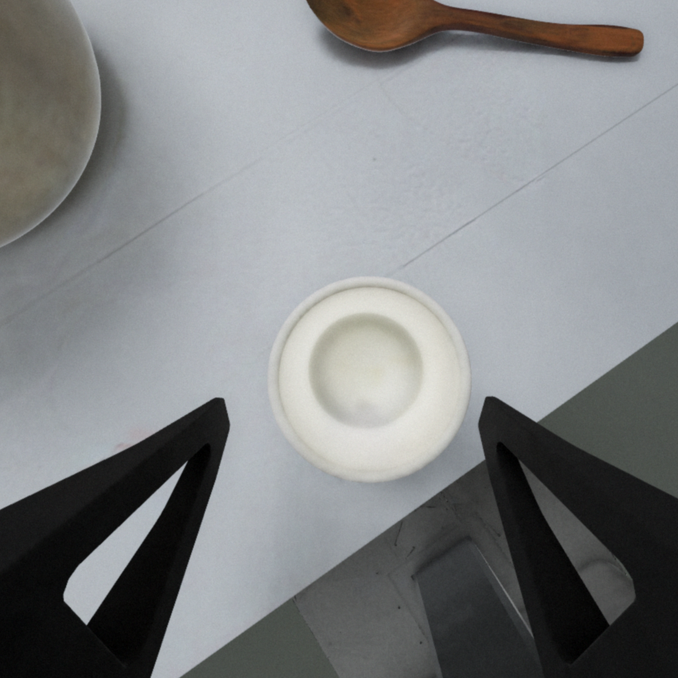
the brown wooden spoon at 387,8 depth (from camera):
17.1 cm
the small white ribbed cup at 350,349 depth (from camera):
16.3 cm
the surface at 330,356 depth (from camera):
16.3 cm
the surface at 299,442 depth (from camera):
10.1 cm
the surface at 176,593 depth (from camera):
9.2 cm
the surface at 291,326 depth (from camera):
10.3 cm
